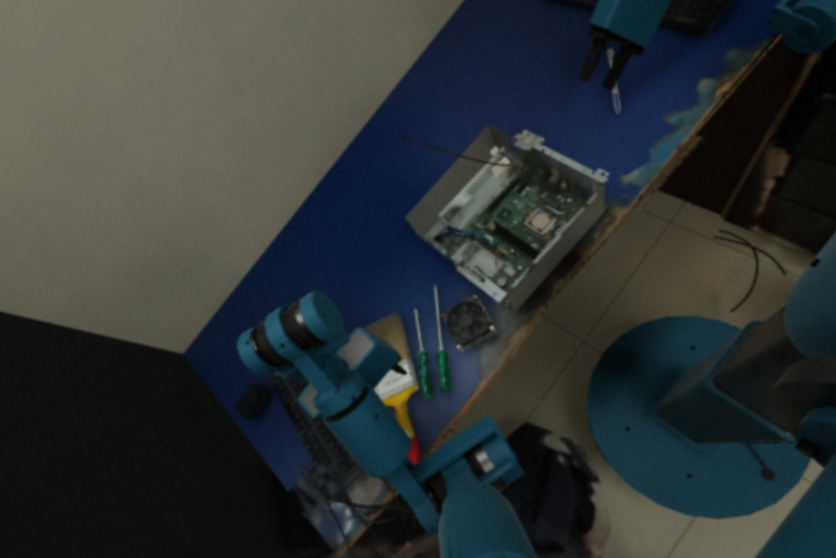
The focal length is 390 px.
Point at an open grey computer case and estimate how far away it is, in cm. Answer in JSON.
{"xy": [535, 239], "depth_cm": 80.2}
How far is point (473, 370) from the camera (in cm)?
77.3
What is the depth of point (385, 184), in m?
1.00
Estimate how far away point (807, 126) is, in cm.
102.5
